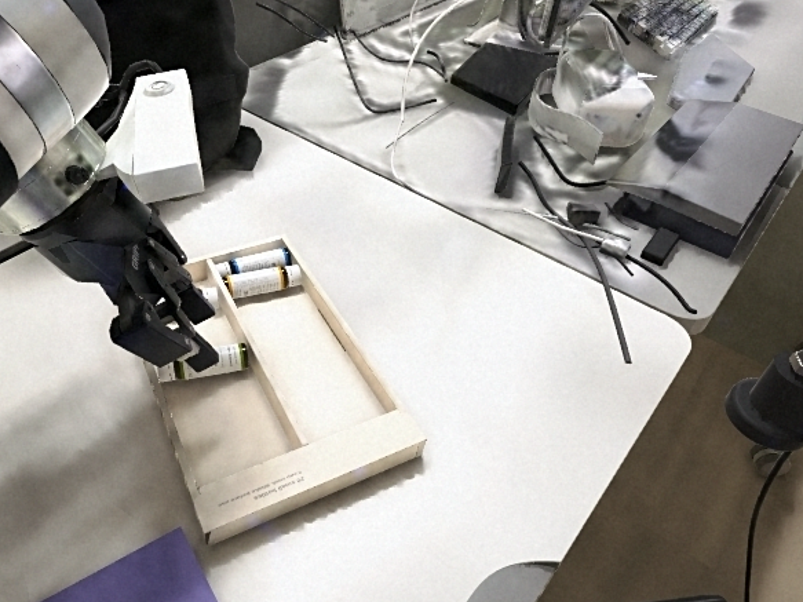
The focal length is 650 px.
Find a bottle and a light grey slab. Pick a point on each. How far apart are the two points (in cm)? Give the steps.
Bottle: at (261, 278), depth ≈ 64.7 cm
Light grey slab: at (710, 59), depth ≈ 111.8 cm
Difference in the image plane ≈ 81.6 cm
Depth difference = 111.8 - 64.7 = 47.1 cm
Total distance = sqrt(difference in the image plane^2 + depth difference^2) = sqrt(81.6^2 + 47.1^2) = 94.2 cm
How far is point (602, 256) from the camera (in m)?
0.725
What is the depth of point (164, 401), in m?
0.527
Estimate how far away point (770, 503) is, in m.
1.288
